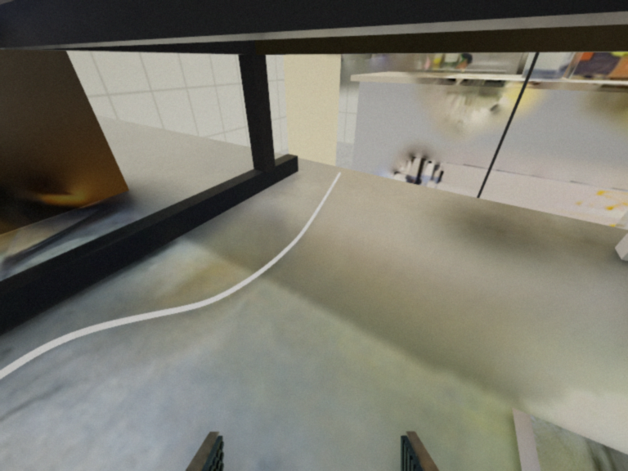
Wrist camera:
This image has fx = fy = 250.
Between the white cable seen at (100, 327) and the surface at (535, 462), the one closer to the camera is the surface at (535, 462).
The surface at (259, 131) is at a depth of 37 cm.
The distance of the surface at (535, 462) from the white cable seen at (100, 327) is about 27 cm.
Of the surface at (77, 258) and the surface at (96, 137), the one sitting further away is the surface at (96, 137).
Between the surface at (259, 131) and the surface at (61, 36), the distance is 27 cm.
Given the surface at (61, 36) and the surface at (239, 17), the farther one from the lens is the surface at (61, 36).
